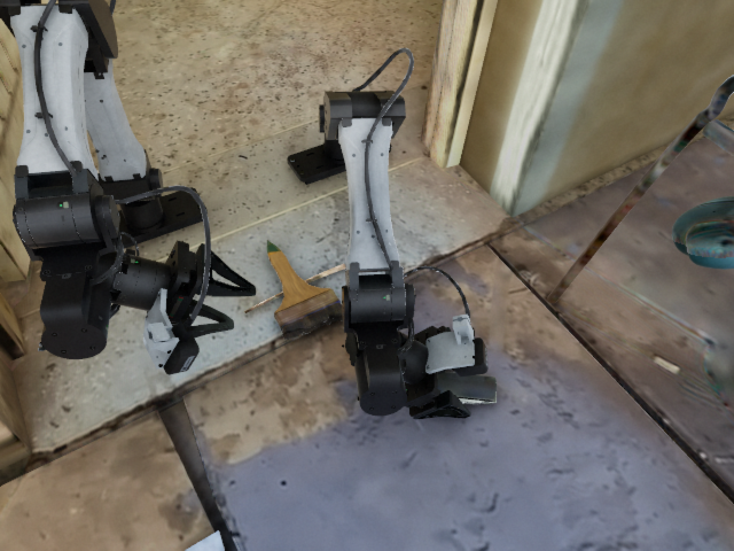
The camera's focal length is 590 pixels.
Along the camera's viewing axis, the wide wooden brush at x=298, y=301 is 0.919 m out.
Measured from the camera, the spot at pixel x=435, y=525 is 0.756 m away.
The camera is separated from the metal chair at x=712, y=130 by 0.697 m.
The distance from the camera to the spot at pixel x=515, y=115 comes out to 0.970 m.
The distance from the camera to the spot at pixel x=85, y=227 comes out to 0.557 m.
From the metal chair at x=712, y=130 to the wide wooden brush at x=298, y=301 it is 0.603 m.
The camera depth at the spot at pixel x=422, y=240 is 1.038 m.
